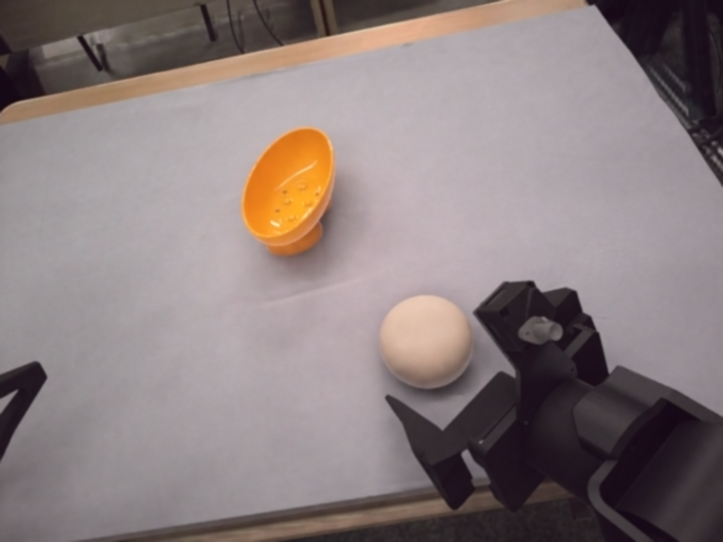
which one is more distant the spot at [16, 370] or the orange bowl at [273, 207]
orange bowl at [273, 207]
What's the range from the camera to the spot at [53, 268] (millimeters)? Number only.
497
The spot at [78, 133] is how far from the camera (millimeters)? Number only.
612
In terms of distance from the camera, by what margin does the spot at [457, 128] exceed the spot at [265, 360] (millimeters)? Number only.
115
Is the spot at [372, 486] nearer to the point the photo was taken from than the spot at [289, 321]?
yep
